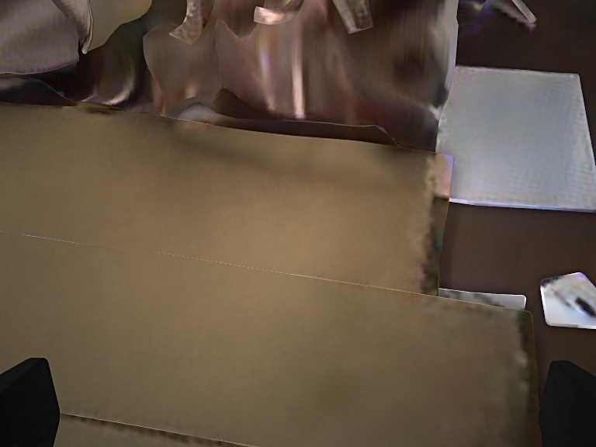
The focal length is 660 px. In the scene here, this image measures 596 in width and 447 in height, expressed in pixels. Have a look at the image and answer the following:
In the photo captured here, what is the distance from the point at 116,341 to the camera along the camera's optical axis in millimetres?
335

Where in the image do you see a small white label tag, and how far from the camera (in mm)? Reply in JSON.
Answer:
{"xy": [572, 306], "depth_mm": 352}

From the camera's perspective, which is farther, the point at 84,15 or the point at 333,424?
the point at 84,15

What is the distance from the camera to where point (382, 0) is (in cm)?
36.5

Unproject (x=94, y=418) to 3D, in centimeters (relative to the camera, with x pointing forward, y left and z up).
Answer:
(31.1, 9.6, -9.2)

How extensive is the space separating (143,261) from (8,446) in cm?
27.1

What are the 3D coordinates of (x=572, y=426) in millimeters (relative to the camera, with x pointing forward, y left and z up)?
(102, -42, -31)

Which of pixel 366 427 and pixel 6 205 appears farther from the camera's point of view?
pixel 6 205

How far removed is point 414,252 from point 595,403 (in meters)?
0.270

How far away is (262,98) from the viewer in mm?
408

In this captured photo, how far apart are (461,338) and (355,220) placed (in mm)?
91

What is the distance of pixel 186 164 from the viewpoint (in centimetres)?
40.9

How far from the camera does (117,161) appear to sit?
41.3 centimetres

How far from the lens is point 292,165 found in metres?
0.406

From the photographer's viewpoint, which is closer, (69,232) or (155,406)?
(155,406)

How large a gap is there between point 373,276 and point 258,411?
0.095 meters

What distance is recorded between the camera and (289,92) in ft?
1.352

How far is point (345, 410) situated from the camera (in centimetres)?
30.9
